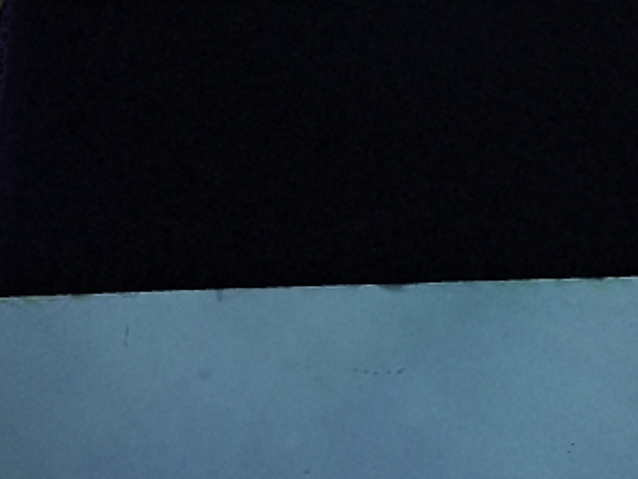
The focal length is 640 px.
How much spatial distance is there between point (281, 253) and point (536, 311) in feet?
0.257

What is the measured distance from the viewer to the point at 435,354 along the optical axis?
0.182 meters

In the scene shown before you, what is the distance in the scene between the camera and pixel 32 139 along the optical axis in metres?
0.220

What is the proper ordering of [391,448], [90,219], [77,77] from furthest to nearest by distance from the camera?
1. [77,77]
2. [90,219]
3. [391,448]

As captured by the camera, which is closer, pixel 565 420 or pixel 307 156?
pixel 565 420

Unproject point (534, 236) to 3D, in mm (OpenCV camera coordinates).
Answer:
(68, 0, 206)

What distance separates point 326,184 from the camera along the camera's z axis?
21.4 cm

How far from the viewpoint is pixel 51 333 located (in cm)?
18.1

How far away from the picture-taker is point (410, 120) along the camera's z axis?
0.748 ft

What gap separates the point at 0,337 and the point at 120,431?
0.045m

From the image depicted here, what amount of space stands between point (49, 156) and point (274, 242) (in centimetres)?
8.3

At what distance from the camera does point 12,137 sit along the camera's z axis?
0.220 m

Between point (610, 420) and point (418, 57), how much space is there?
0.142 m

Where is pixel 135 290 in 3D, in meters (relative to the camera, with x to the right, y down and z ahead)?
(-0.056, 0.016, 0.192)

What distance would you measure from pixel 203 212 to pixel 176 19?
86 millimetres

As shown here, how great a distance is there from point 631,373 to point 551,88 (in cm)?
10.7

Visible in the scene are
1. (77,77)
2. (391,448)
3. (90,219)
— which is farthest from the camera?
(77,77)

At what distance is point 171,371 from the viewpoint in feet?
0.583

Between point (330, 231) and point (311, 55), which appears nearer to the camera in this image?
point (330, 231)

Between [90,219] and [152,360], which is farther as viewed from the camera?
[90,219]

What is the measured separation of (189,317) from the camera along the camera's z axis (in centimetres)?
18.4

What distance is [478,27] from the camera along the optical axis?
25.1 centimetres

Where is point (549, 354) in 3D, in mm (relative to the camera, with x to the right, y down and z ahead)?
(66, 34, 183)
